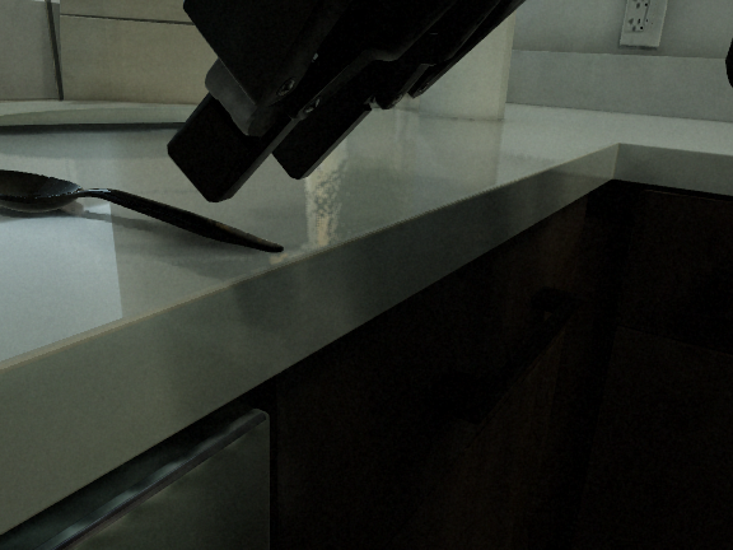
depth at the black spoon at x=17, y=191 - 23.8 centimetres
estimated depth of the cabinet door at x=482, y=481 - 47.8 centimetres
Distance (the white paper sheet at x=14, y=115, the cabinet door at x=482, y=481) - 44.3 centimetres
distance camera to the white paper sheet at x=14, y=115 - 40.6 centimetres
